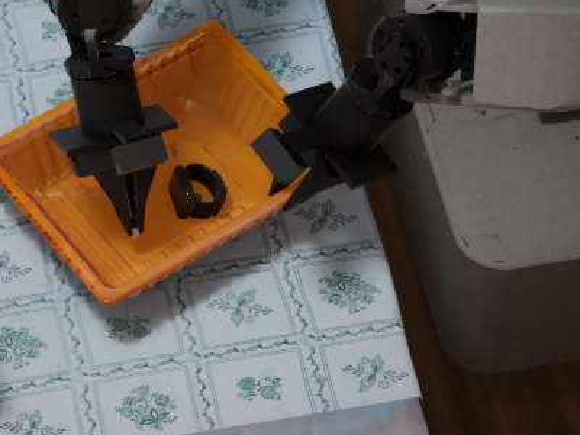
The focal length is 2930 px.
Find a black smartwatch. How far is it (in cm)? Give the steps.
Pixel: (193, 206)
Endpoints: (168, 191), (227, 191)
Span in the image = 227 - 168 = 59 px
True span: about 5.5 cm
Depth = focal length * true span / span in the image = 2930 * 5.5 / 59 = 273.1 cm
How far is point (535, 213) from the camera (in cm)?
293.9
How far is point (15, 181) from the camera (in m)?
2.605
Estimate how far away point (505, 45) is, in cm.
244.0
